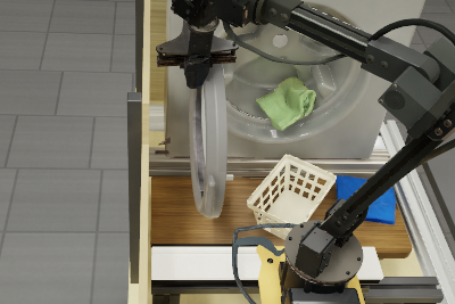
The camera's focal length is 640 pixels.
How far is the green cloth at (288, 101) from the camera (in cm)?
108.4
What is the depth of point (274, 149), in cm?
113.2
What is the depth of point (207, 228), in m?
1.069
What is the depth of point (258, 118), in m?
1.122
